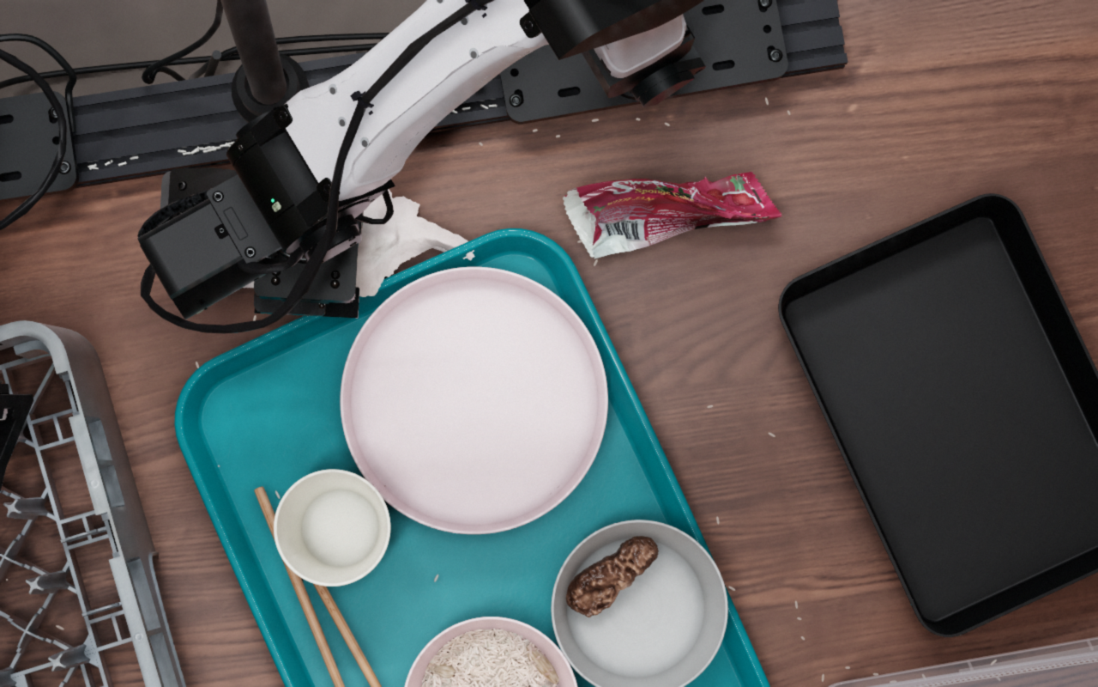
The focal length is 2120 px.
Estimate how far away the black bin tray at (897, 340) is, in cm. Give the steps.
Real span ~ 27.2 cm
Edges: (887, 235), (1052, 592)
Span in the image = sqrt((1052 - 887)**2 + (592 - 235)**2) = 393 px
Distance = focal length * real span / span in the image = 2120 * 27.2 / 393 = 146.7 cm
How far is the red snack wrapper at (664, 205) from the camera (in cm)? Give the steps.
Real span ~ 13.5 cm
Edges: (573, 225), (759, 186)
Span in the image = sqrt((759 - 573)**2 + (225 - 186)**2) = 190 px
Distance = focal length * real span / span in the image = 2120 * 13.5 / 190 = 150.6 cm
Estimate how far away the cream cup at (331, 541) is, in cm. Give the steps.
Real span ~ 7.7 cm
Edges: (331, 468), (331, 586)
Span in the image = 586 - 468 = 118 px
Distance = focal length * real span / span in the image = 2120 * 7.7 / 118 = 138.3 cm
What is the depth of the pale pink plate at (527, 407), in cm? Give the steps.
Real span ~ 18.6 cm
Edges: (339, 400), (608, 400)
Span in the image = 608 - 339 = 269 px
Distance = focal length * real span / span in the image = 2120 * 18.6 / 269 = 146.6 cm
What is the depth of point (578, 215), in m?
1.500
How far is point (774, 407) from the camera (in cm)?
149.9
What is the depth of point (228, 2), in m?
1.175
